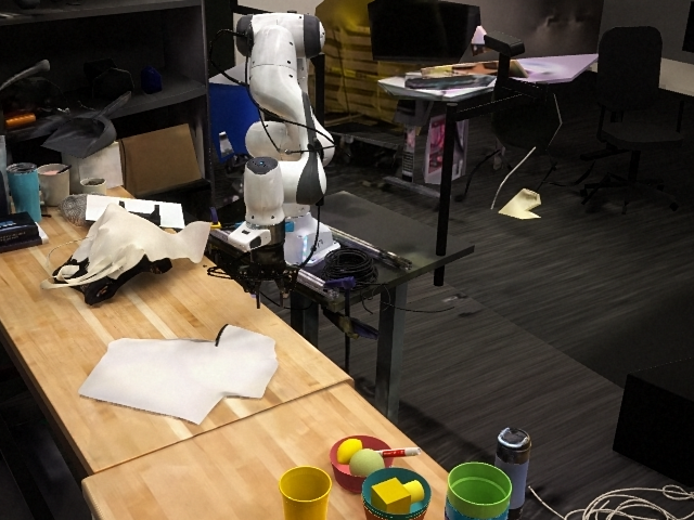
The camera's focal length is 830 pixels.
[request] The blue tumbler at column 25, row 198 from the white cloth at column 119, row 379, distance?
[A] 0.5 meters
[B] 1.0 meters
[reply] [B]
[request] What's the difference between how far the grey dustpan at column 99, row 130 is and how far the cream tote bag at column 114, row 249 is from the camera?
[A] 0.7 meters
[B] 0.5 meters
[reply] [A]
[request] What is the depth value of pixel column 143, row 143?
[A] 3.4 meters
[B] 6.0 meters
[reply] [A]
